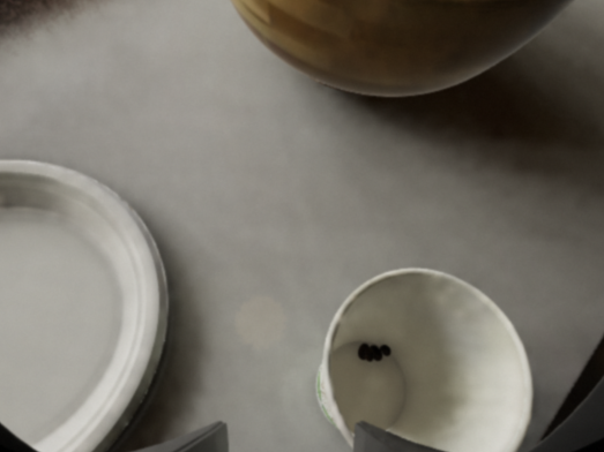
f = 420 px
Find the depth of the point at <305, 230>. In cm, please.
Answer:
31.8 cm.
Find the depth of the point at <420, 31>. In cm, please.
Answer:
24.3 cm.
Find the depth of the point at <169, 285>. In cm, please.
Answer:
28.8 cm.
Find the depth of the point at <383, 317>. In cm, please.
Answer:
24.1 cm.
Find the depth of the point at <433, 268>. In cm, please.
Answer:
31.9 cm.
Find the depth of the point at <76, 325>. In cm, please.
Answer:
26.7 cm.
